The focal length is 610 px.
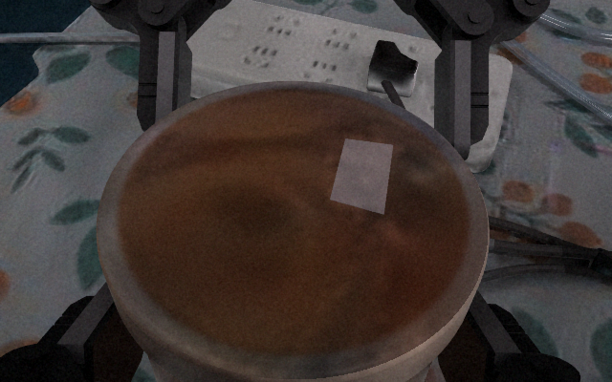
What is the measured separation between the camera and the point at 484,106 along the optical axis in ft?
0.642

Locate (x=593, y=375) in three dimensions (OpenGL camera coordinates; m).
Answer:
(0.134, -0.086, -0.283)

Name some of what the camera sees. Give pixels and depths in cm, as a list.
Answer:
- thin translucent tubing (592,101): 40.0 cm

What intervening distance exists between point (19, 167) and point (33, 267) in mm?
78

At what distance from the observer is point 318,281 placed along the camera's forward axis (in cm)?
11.6

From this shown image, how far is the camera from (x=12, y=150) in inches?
14.69

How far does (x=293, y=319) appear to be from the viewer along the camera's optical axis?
11.0 centimetres

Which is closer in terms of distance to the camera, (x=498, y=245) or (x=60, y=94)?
(x=498, y=245)

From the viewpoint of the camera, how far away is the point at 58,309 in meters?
0.301

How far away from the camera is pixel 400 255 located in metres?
0.120

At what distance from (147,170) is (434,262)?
0.065m

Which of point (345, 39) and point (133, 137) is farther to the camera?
point (345, 39)

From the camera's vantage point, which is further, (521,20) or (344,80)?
(344,80)

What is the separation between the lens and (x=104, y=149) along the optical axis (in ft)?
1.231

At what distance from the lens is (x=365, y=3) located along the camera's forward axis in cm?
49.0

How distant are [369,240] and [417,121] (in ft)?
0.129

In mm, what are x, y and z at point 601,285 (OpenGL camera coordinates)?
(154, -49, -316)

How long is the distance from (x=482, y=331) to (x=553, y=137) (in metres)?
0.302
